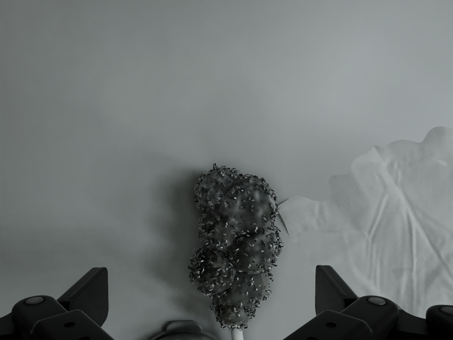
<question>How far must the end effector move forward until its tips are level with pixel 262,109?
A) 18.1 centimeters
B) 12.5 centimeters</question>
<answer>B</answer>
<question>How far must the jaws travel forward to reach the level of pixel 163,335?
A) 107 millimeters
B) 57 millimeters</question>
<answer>A</answer>
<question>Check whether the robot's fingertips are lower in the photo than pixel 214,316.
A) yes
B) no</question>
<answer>B</answer>
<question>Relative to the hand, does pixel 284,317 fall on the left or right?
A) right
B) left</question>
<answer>A</answer>
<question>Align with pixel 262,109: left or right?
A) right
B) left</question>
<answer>A</answer>
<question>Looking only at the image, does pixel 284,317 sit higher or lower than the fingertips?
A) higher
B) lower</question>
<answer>B</answer>
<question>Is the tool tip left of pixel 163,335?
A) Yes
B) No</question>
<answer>B</answer>
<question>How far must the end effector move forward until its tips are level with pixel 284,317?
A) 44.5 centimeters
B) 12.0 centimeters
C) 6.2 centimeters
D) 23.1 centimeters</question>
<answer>B</answer>
